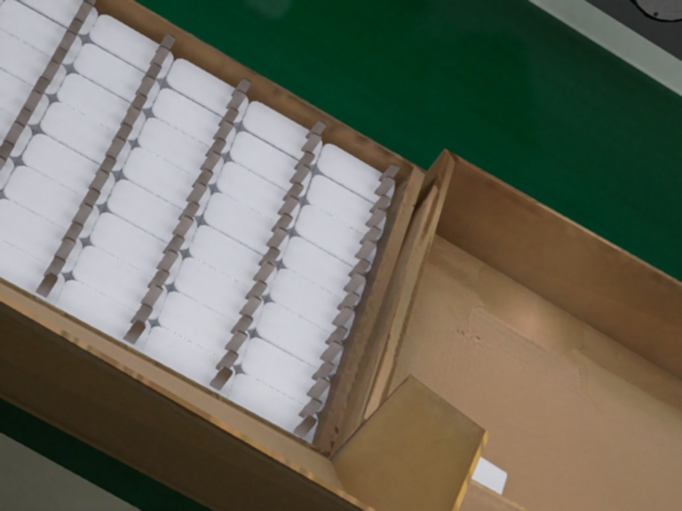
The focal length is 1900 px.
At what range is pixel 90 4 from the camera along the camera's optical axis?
1083 millimetres

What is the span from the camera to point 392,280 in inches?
43.49

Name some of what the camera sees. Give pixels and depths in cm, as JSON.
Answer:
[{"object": "white charger", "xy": [121, 39], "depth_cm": 110.3}]

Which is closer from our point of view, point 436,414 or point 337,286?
point 436,414

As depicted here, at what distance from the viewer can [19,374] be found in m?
0.66

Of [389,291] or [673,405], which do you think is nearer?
[389,291]

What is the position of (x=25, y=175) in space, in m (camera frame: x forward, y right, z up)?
(0.997, -0.165, 0.042)

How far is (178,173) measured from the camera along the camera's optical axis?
3.462 ft

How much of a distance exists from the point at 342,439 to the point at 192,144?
7.70 inches

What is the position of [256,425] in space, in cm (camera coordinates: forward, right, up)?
(93.5, -4.2, -8.3)

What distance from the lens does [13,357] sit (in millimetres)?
648

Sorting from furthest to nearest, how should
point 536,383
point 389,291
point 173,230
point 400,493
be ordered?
point 536,383 > point 389,291 > point 173,230 > point 400,493

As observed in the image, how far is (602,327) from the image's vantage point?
48.28 inches

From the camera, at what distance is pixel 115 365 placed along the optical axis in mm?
630

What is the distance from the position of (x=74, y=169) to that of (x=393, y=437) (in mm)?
251

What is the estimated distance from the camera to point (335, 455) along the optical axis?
0.95m

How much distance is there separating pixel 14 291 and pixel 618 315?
1.467 ft

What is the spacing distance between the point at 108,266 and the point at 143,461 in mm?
311
